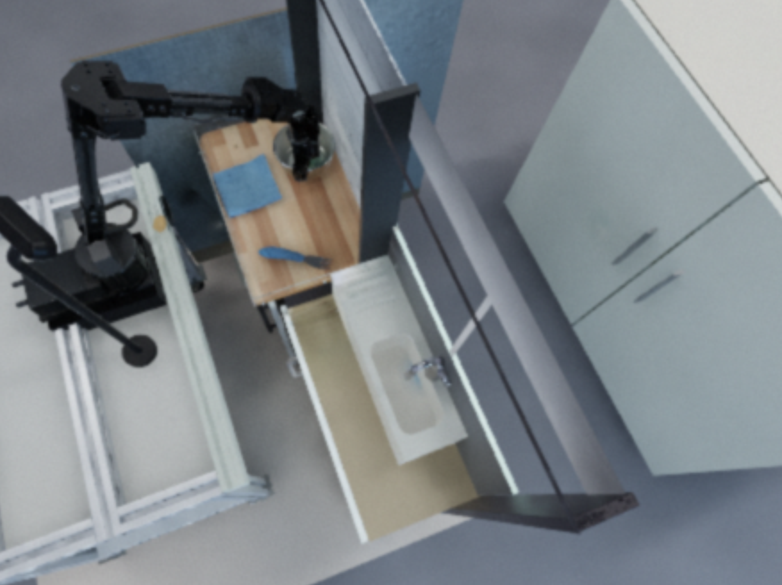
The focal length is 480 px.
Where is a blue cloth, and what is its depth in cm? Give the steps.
Location: (247, 189)
Edge pixels: (221, 196), (272, 176)
Apparent span = √((272 - 221)² + (196 - 176)²) = 55 px
Real span ≈ 10.8 cm
Distance = focal length · real span / apparent span = 480 · 10.8 / 55 = 94.3 cm
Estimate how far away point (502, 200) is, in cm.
157.4
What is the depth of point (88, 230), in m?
0.737
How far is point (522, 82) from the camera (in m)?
1.734
